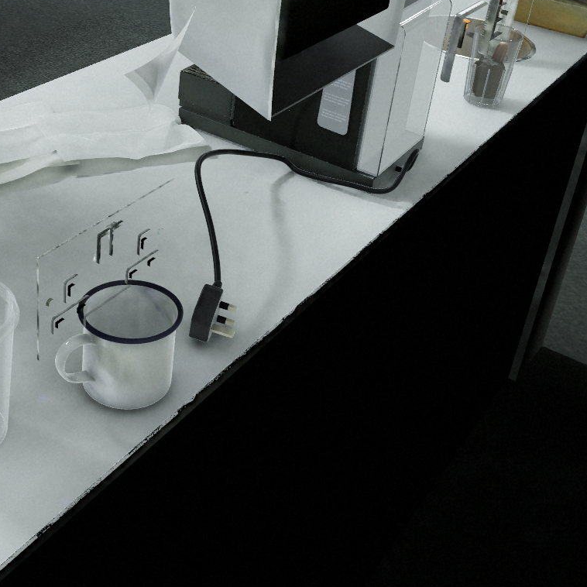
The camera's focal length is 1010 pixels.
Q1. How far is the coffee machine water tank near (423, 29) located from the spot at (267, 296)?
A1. 0.41m

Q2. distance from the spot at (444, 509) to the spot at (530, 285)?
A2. 0.53m

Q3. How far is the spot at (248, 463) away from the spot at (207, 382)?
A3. 0.18m

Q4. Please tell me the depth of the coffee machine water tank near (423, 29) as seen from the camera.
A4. 1.23m

